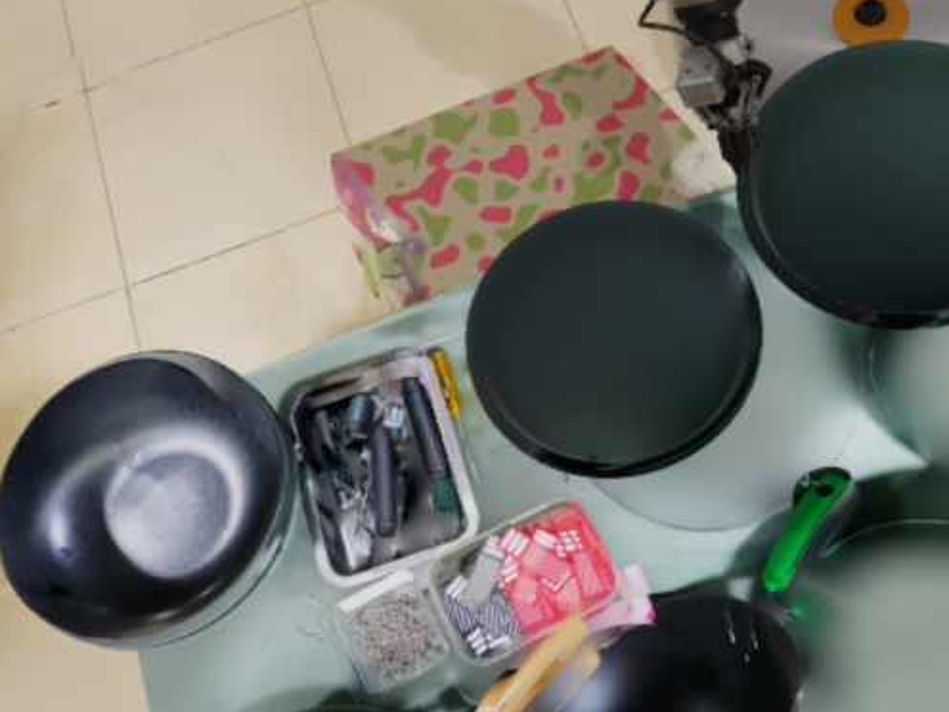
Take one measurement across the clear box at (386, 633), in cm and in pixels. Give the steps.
True span ≈ 10.1 cm
Endpoints: (347, 652), (432, 612)
Span in the image = √((432 − 347)² + (652 − 612)²) = 94 px
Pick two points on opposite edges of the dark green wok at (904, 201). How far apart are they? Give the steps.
True span ≈ 30.2 cm
Endpoints: (904, 40), (904, 321)
Span in the image = 321 − 40 = 281 px
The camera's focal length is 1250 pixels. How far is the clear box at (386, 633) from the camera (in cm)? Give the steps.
Depth = focal length × true span ÷ span in the image = 1250 × 10.1 ÷ 94 = 134.3 cm
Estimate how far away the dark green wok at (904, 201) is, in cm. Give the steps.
Depth = focal length × true span ÷ span in the image = 1250 × 30.2 ÷ 281 = 134.3 cm
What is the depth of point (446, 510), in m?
1.39
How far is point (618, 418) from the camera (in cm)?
140.7
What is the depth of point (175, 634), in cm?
128.8
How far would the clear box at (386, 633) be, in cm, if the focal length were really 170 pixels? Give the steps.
Depth = focal length × true span ÷ span in the image = 170 × 10.1 ÷ 94 = 18.3 cm
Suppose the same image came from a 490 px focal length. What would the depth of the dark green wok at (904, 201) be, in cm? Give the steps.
Depth = focal length × true span ÷ span in the image = 490 × 30.2 ÷ 281 = 52.7 cm
